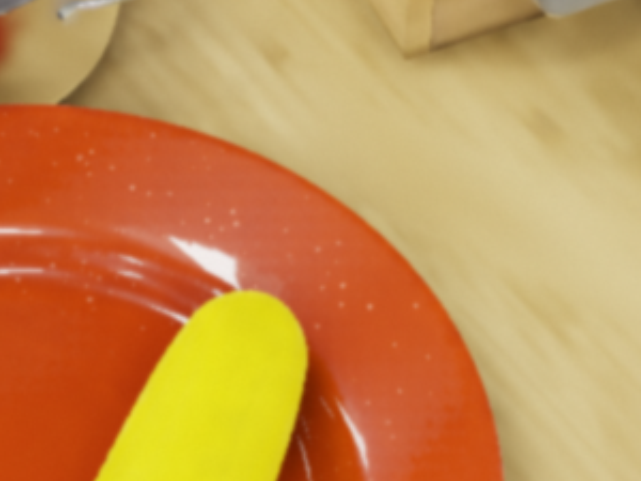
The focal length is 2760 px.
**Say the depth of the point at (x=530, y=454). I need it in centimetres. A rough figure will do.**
73

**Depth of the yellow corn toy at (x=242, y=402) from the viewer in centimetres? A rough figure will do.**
69

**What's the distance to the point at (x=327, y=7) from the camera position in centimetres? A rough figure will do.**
84

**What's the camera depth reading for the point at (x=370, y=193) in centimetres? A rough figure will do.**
79

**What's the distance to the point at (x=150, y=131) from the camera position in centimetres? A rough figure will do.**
77

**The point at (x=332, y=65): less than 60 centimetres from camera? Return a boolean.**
false

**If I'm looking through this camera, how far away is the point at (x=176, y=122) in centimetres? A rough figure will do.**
81

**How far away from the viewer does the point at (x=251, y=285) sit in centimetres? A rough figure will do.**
75

